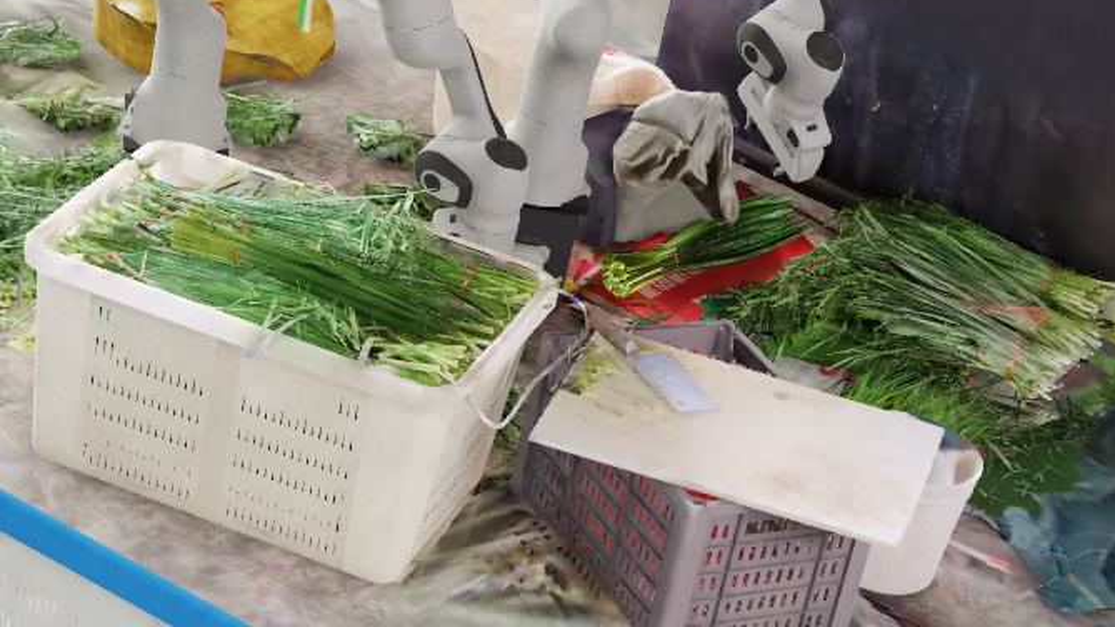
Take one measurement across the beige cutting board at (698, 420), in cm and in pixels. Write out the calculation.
Actual size ≈ 53.7 cm
Edge pixels: (566, 375), (919, 497)
Apparent size = √((919 − 566)² + (497 − 375)²) = 373 px
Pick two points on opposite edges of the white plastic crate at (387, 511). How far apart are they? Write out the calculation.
Actual size ≈ 73.5 cm
Edge pixels: (21, 263), (492, 441)
Apparent size = √((492 − 21)² + (441 − 263)²) = 504 px
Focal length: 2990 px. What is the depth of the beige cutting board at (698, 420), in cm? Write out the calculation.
Depth = focal length × actual size / apparent size = 2990 × 53.7 / 373 = 430.5 cm
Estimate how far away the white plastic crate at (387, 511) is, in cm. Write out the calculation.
Depth = focal length × actual size / apparent size = 2990 × 73.5 / 504 = 436.0 cm
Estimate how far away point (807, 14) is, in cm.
489.3
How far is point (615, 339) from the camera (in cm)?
441.9
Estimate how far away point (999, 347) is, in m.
4.962
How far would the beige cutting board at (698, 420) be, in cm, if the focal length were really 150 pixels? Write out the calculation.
Depth = focal length × actual size / apparent size = 150 × 53.7 / 373 = 21.6 cm
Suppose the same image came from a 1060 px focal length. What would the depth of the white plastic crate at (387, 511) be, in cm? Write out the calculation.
Depth = focal length × actual size / apparent size = 1060 × 73.5 / 504 = 154.6 cm
